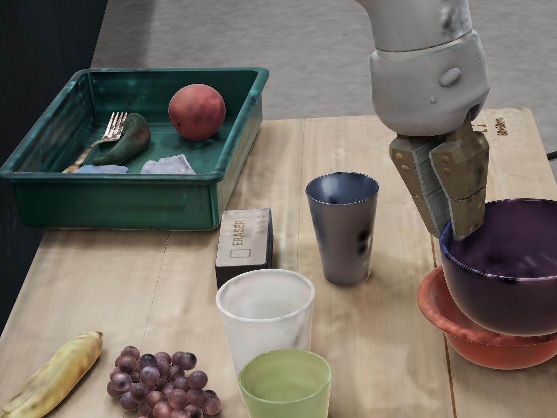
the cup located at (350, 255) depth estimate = 1.286 m
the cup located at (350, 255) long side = 0.118 m
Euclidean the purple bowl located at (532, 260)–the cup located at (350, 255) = 0.234 m
